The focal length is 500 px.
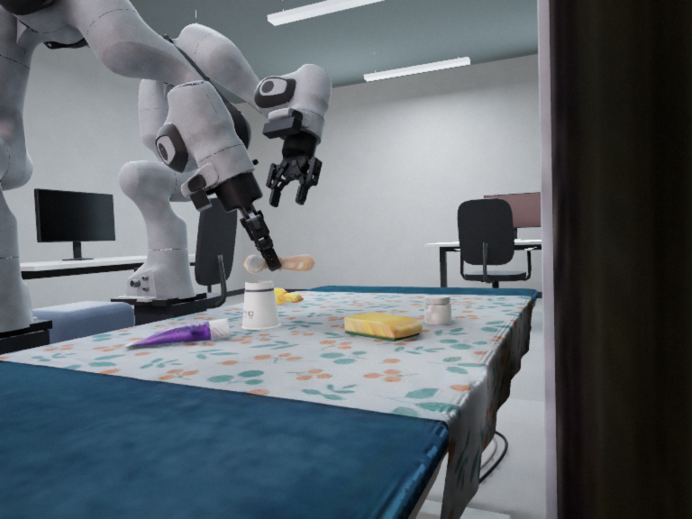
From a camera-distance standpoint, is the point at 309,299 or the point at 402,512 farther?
the point at 309,299

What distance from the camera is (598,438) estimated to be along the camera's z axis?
455 millimetres

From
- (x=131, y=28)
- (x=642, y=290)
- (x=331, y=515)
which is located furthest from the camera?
(x=131, y=28)

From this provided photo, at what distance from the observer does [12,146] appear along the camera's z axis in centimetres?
98.9

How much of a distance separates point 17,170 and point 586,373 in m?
1.079

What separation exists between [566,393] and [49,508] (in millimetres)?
442

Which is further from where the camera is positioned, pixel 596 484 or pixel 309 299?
pixel 309 299

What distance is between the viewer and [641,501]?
417 mm

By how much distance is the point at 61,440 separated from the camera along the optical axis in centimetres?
43.5

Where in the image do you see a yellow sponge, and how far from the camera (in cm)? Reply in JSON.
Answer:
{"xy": [395, 331], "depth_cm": 77.6}

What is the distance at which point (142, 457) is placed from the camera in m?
0.394

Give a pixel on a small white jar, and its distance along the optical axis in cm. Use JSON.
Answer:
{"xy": [433, 314], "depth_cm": 91.0}

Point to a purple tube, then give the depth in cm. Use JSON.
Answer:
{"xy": [174, 337], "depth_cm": 81.3}

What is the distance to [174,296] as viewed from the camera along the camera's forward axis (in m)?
1.382

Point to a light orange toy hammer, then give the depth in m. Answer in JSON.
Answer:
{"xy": [295, 264], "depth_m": 0.895}

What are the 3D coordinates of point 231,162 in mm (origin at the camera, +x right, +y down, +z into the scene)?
(-192, -162, 832)

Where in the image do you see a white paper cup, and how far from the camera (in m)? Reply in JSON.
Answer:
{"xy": [267, 316], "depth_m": 0.932}

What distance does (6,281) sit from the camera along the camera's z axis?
0.958 metres

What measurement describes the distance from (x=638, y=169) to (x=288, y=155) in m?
0.826

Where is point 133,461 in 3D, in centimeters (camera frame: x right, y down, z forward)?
(-16.5, 15.7, 38.7)

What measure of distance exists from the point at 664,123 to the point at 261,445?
40.7 centimetres

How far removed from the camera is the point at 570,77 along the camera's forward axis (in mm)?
464
